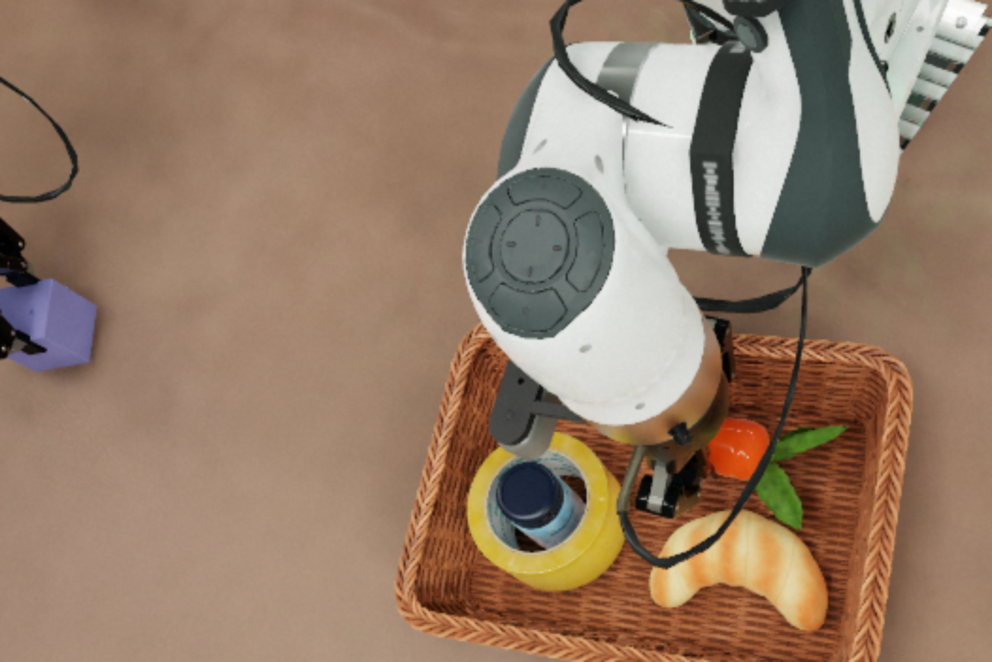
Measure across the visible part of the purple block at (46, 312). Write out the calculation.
True size ≈ 8.3 cm
Endpoints: (40, 281), (57, 367)
Apparent size = √((57 − 40)² + (367 − 281)²) = 88 px
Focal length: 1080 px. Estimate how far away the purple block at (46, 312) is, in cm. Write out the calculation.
Depth = focal length × true size ÷ apparent size = 1080 × 8.3 ÷ 88 = 101.9 cm
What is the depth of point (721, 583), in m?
0.780
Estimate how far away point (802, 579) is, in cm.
73.6
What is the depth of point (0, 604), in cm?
95.4
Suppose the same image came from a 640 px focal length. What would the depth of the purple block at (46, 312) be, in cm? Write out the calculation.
Depth = focal length × true size ÷ apparent size = 640 × 8.3 ÷ 88 = 60.4 cm
